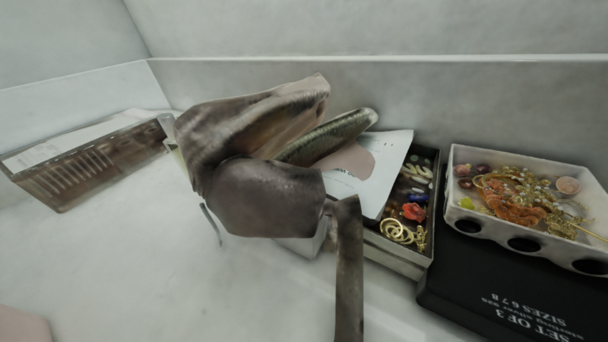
Query: Note to self: check how much farther the spot at (x=475, y=74) is from the camera than the gold hoop earrings near (x=401, y=240).
(A) 2.6 centimeters
(B) 4.5 centimeters
Result: (A)
Query: How far back from the lens is the brownish plastic box near (x=81, y=172)?
(A) 29.5 centimeters
(B) 77.0 centimeters
(C) 47.7 centimeters
(D) 18.3 centimeters
Result: (A)
Query: Check: the cloth bag near (x=240, y=183) nearer than 20 centimeters to camera?
(A) No
(B) Yes
Result: (B)
Query: Straight-line distance, the pink bead near (x=572, y=187) to the gold hoop earrings near (x=401, y=240)?
(A) 16.8 centimeters
(B) 8.1 centimeters
Result: (A)
Query: depth from camera for the pink bead near (x=572, y=187)
(A) 28.2 centimeters
(B) 44.5 centimeters
(C) 70.2 centimeters
(D) 17.9 centimeters
Result: (D)
Query: how far is the cloth bag near (x=240, y=183) from the brownish plastic box near (x=81, y=172) in real life
(A) 91.7 centimeters
(B) 55.5 centimeters
(C) 151.5 centimeters
(D) 33.6 centimeters
Result: (D)
